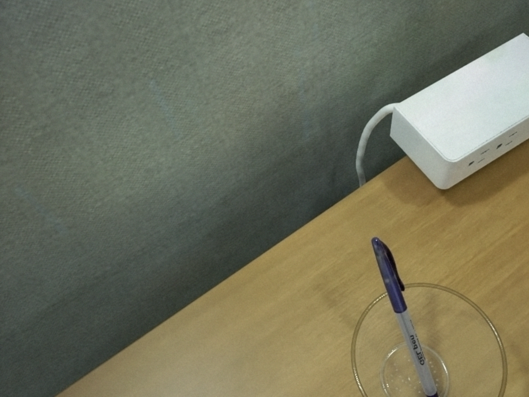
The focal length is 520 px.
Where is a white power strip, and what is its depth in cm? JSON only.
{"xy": [438, 135], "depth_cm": 40.4}
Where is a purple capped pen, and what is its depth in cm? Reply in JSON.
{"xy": [381, 253], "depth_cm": 32.8}
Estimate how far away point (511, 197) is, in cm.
46.2
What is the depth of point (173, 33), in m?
0.36
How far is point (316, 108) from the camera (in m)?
0.52
